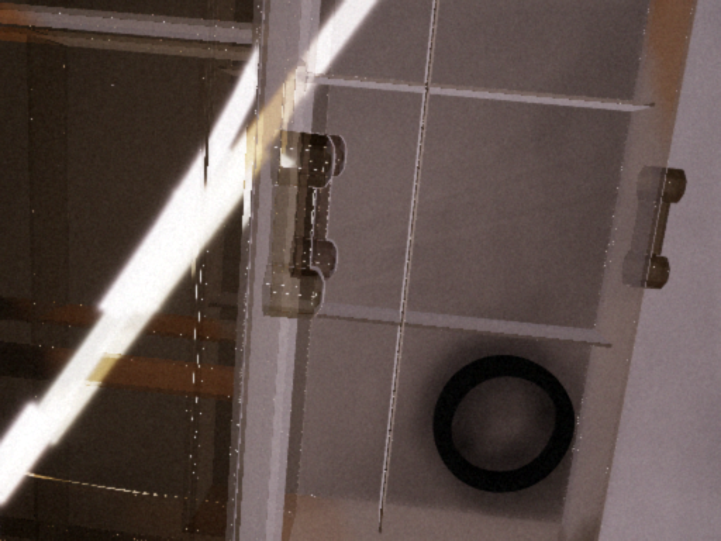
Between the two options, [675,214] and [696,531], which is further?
[696,531]

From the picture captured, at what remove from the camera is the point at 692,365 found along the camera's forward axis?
0.673ft

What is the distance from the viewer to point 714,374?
205 millimetres

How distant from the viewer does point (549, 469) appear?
0.200 metres

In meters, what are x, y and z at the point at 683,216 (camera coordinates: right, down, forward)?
(0.104, -0.017, 0.196)

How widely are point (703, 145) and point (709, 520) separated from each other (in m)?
0.131

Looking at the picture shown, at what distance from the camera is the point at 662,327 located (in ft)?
0.667

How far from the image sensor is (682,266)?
19.9 cm

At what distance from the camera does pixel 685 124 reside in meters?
0.191

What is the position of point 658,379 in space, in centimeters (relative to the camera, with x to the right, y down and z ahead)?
(10.1, 3.7, 20.7)

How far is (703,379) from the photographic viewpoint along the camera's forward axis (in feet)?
0.675

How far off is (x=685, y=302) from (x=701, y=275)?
0.033 feet

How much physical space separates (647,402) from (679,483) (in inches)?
1.30

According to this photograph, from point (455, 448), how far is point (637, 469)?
6.7 cm

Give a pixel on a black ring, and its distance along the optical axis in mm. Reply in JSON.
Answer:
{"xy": [551, 451], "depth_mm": 200}

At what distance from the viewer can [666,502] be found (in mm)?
215
